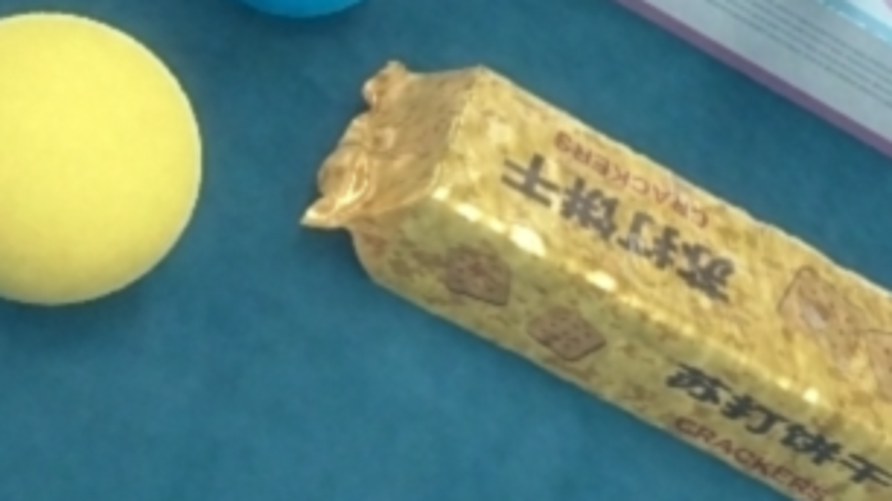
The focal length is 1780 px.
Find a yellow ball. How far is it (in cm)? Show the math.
Location: (36, 158)
Edges: (46, 15), (46, 305)
Size in pixels = 305 − 15 = 290 px
Real size ≈ 6.0 cm
Depth = focal length × real size / size in pixels = 1780 × 6.0 / 290 = 36.8 cm
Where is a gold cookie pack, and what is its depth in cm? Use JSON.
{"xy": [488, 202], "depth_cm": 43.3}
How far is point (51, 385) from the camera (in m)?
0.382
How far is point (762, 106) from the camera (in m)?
0.581
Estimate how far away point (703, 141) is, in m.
0.553
